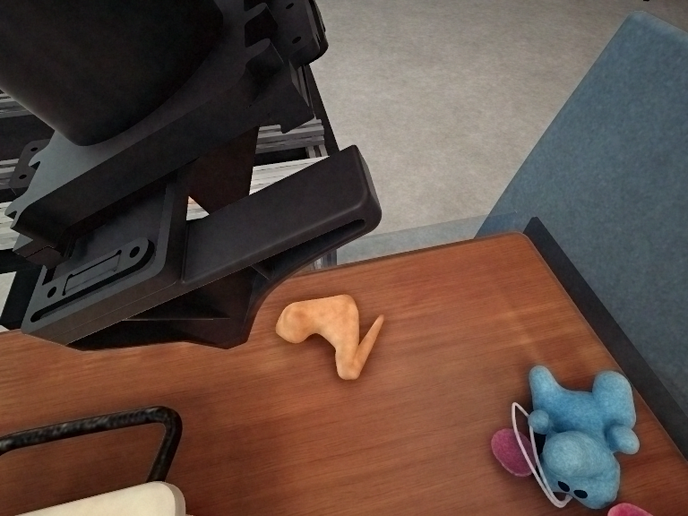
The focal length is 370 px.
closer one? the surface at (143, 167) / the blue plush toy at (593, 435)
surface at (143, 167)

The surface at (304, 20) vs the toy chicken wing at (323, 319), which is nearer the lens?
surface at (304, 20)

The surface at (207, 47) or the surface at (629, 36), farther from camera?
surface at (629, 36)

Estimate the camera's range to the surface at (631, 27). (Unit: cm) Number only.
25

